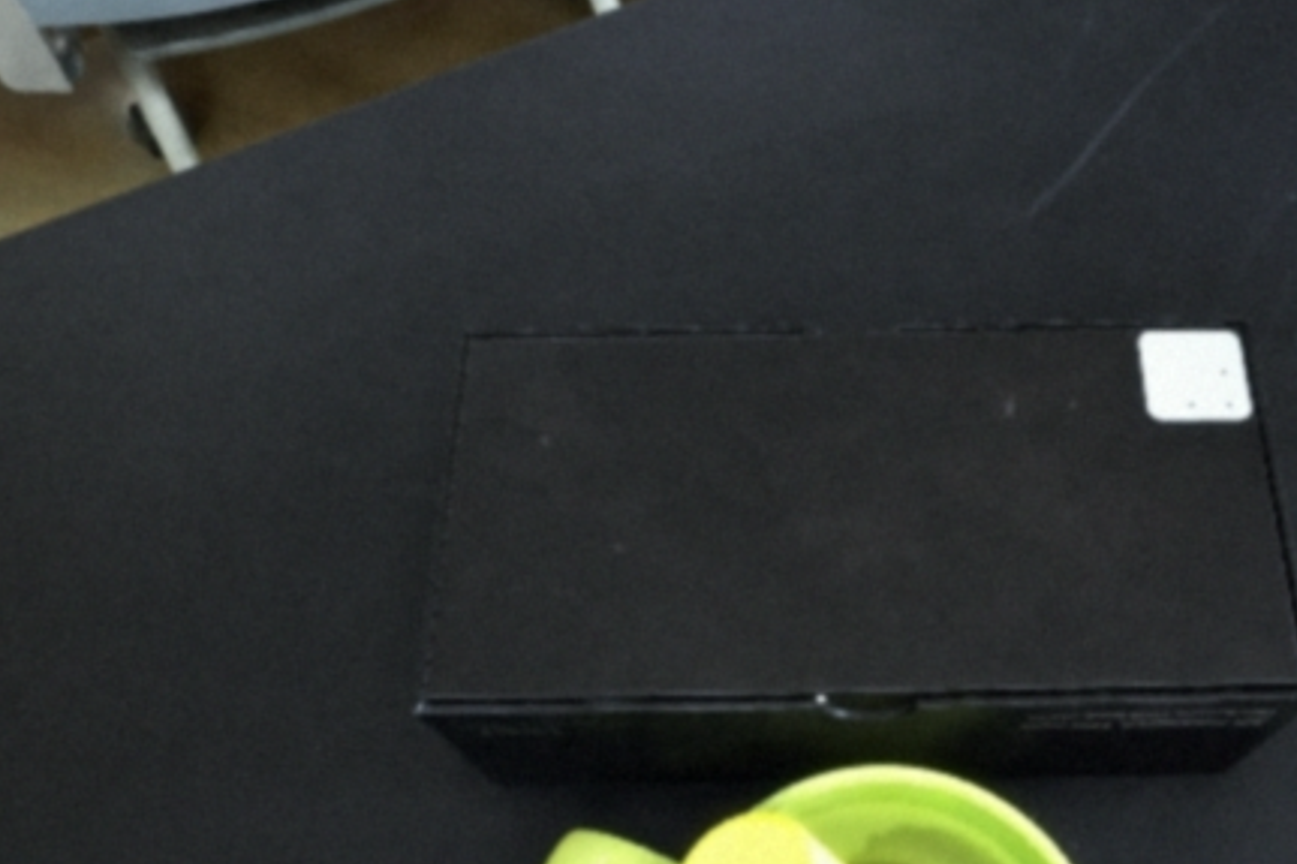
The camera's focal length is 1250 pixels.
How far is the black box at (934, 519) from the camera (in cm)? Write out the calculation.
True span ≈ 19.4 cm
Edges: (445, 527), (1272, 514)
Apparent span = √((1272 − 445)² + (527 − 514)²) = 827 px
Depth = focal length × true span / apparent span = 1250 × 19.4 / 827 = 29.3 cm
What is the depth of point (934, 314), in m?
0.41
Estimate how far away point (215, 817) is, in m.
0.34
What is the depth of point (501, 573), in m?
0.29
